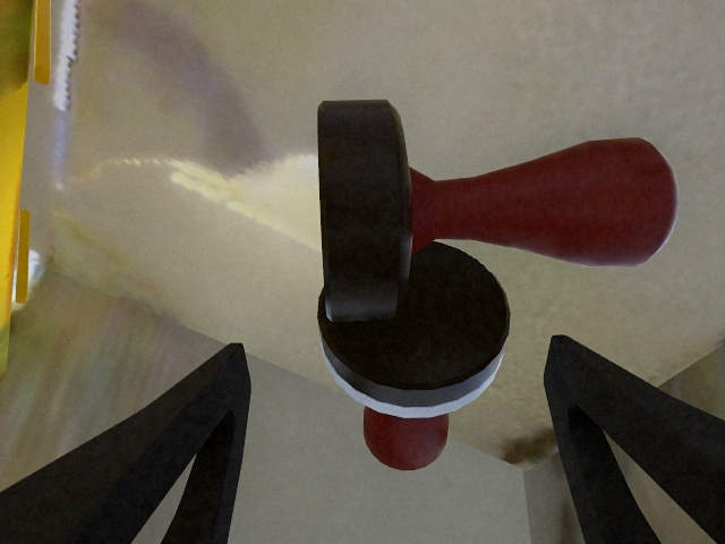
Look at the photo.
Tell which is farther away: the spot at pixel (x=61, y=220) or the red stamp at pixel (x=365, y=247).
the spot at pixel (x=61, y=220)
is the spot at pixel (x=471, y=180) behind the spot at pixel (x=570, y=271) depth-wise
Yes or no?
no
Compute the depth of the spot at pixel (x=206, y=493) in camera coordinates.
99 mm
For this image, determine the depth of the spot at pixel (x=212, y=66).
114 mm
